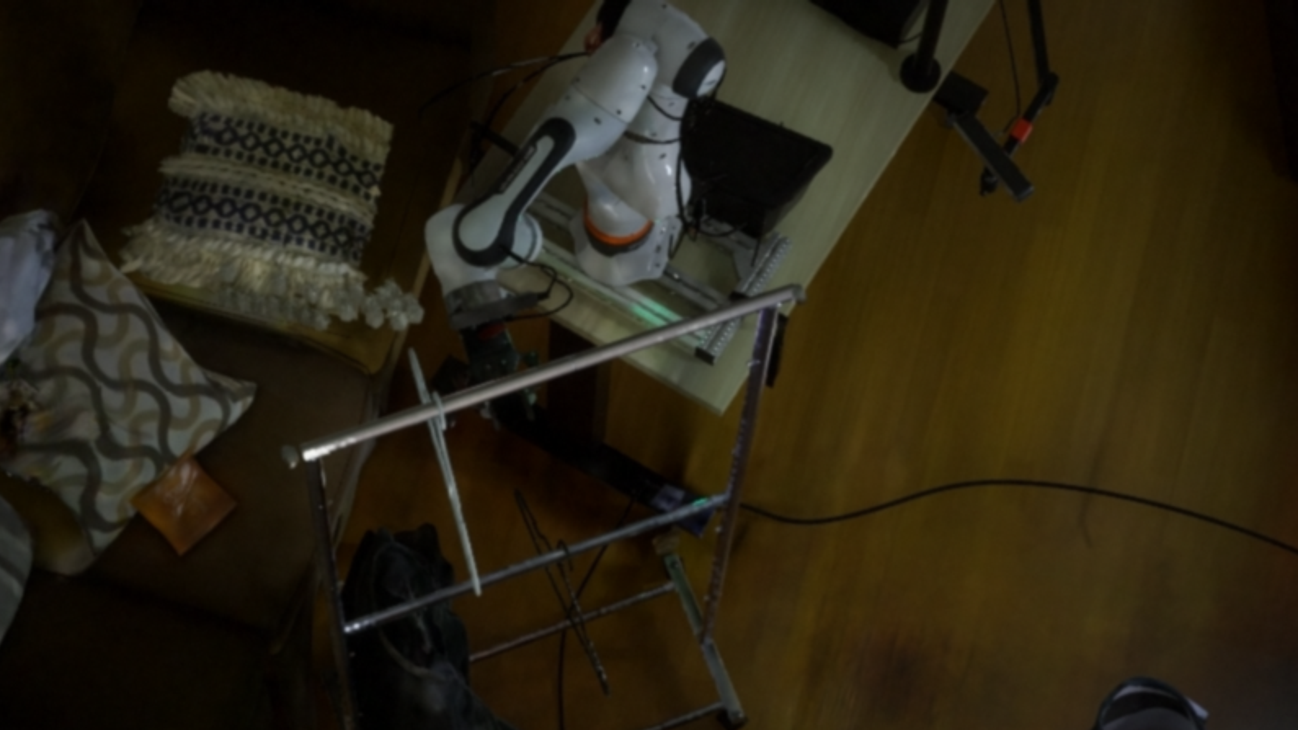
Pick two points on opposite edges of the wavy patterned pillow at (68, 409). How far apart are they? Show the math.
Physical span ≈ 38.5 cm
Edge pixels: (8, 473), (158, 316)
Apparent span = √((158 - 8)² + (473 - 316)²) = 217 px
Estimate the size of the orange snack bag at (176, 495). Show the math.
Physical span ≈ 13.6 cm
Edge pixels: (157, 475), (210, 530)
Apparent span = √((210 - 157)² + (530 - 475)²) = 76 px
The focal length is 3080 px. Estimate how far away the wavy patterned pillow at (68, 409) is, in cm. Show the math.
Depth = focal length × physical span / apparent span = 3080 × 38.5 / 217 = 546.5 cm
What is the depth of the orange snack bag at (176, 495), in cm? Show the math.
Depth = focal length × physical span / apparent span = 3080 × 13.6 / 76 = 551.2 cm
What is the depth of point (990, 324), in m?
6.31
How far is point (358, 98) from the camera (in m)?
5.87
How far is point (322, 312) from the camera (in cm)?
558.1
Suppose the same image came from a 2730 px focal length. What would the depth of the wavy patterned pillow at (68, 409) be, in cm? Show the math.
Depth = focal length × physical span / apparent span = 2730 × 38.5 / 217 = 484.4 cm
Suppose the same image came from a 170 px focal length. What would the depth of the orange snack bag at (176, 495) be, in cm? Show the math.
Depth = focal length × physical span / apparent span = 170 × 13.6 / 76 = 30.4 cm
